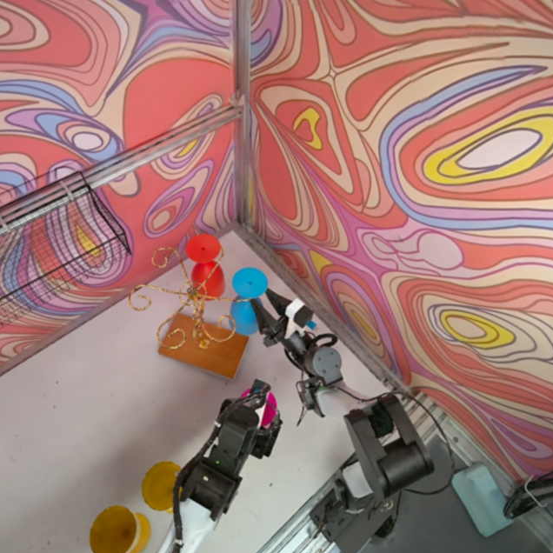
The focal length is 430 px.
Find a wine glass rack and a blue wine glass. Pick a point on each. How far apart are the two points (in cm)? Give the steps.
Wine glass rack: at (221, 359), depth: about 111.3 cm
Blue wine glass: at (253, 281), depth: about 90.2 cm
Difference in the image plane: about 24.1 cm
Depth difference = 111.3 - 90.2 = 21.1 cm
Total distance = sqrt(difference in the image plane^2 + depth difference^2) = sqrt(24.1^2 + 21.1^2) = 32.0 cm
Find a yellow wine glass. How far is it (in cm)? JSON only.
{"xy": [110, 530], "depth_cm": 84.4}
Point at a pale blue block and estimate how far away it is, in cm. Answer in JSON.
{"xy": [489, 497], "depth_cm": 96.2}
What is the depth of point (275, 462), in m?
0.999
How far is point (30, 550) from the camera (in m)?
0.890
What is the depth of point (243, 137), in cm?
113.0
